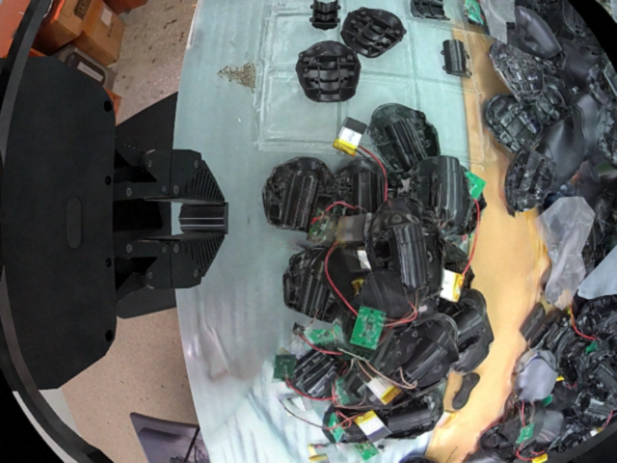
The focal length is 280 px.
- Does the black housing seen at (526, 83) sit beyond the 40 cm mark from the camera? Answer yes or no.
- No.
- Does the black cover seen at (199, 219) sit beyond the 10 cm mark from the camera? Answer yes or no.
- Yes.
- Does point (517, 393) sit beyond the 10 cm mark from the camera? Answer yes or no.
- Yes.
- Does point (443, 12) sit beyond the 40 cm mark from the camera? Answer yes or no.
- No.
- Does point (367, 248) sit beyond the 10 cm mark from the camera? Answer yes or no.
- Yes.
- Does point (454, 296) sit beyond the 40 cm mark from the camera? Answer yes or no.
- No.
